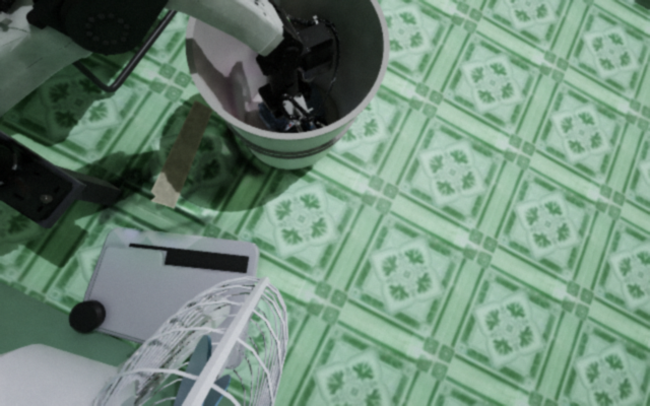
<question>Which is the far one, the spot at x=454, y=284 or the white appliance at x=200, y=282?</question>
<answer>The spot at x=454, y=284.</answer>
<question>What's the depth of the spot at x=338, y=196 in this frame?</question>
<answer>72.2 centimetres.</answer>
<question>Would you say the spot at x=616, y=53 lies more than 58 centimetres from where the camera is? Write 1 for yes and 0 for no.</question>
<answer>1</answer>
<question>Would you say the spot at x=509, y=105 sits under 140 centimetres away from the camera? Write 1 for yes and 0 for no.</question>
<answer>1</answer>
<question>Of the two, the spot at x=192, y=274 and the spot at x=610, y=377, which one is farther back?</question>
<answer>The spot at x=610, y=377.</answer>
